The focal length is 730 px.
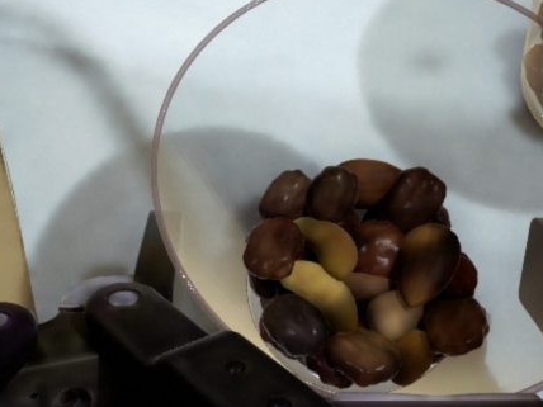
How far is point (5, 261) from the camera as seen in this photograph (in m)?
0.190

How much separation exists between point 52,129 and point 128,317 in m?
0.109

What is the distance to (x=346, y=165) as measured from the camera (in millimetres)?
184

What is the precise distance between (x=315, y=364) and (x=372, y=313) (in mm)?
18

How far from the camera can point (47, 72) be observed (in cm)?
21.3

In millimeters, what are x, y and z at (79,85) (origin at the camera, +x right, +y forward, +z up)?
(-56, 211, 34)

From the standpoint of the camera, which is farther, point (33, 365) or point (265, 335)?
point (265, 335)

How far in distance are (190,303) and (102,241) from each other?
1.12 inches

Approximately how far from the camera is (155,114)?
0.208m

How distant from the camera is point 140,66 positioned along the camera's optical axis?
0.216 meters

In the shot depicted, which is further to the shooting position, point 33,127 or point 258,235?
point 33,127

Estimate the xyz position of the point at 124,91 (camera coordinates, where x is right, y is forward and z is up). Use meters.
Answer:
(-0.042, 0.211, 0.032)

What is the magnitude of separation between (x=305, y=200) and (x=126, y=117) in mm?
61

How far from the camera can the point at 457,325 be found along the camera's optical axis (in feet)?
0.527

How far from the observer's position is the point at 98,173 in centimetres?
19.9

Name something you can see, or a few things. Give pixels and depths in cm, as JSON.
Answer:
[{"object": "cashew", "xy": [331, 241], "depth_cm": 17.2}, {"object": "almond", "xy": [426, 250], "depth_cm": 17.1}, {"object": "pale beige nut", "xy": [381, 321], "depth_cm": 16.8}, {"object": "raisin", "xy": [283, 188], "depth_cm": 17.7}, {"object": "dark brown dried fruit", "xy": [416, 209], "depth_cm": 17.8}]

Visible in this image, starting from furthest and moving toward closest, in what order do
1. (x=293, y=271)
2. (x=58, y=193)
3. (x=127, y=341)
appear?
(x=58, y=193) → (x=293, y=271) → (x=127, y=341)

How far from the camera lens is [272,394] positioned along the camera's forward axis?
8.9 centimetres
